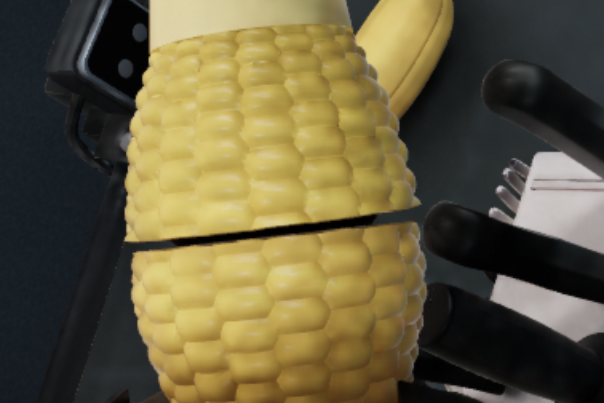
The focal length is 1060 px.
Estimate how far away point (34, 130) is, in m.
0.82
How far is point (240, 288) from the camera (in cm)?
12.5
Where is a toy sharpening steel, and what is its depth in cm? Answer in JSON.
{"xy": [587, 383], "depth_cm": 22.9}
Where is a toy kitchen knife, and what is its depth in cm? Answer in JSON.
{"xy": [516, 255], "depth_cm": 22.0}
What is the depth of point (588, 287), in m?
0.23
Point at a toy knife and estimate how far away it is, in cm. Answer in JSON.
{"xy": [531, 83], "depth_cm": 22.2}
